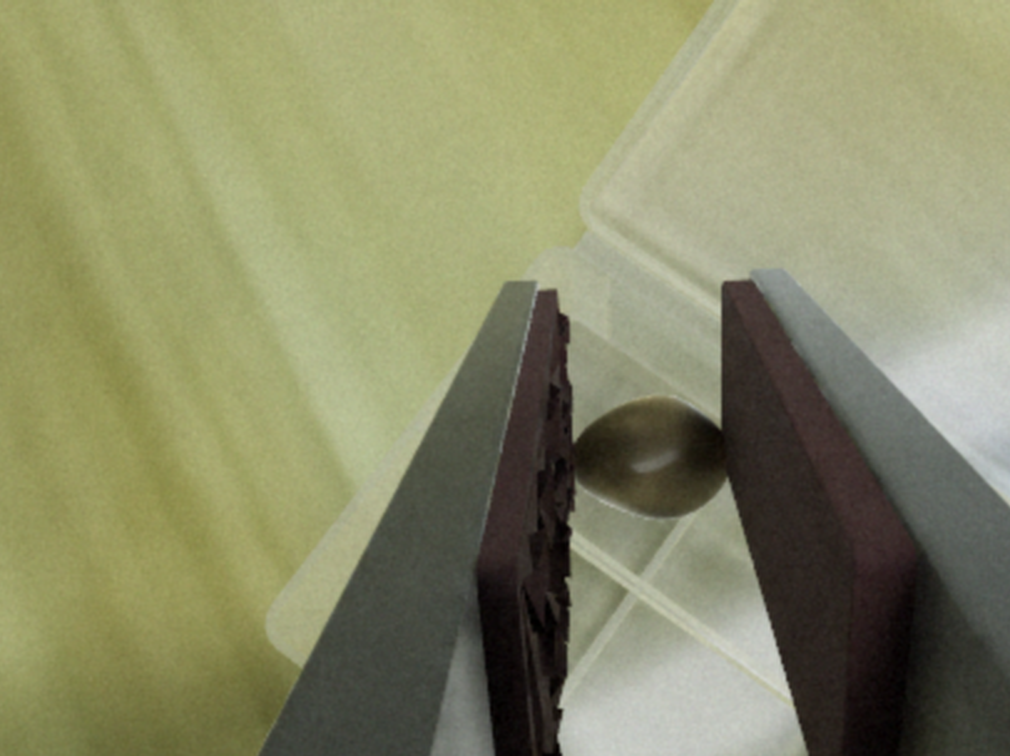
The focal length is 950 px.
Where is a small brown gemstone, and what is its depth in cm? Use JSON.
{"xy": [645, 436], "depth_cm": 9.6}
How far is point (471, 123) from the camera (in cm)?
15.8
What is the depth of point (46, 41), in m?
0.16
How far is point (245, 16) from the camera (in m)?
0.16
